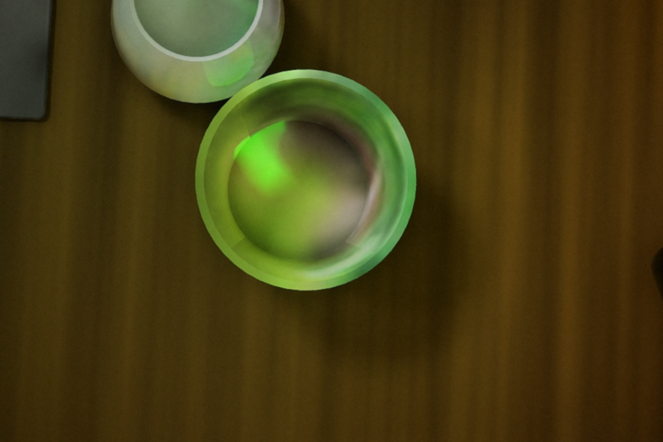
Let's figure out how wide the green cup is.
Something like 7.5 cm.
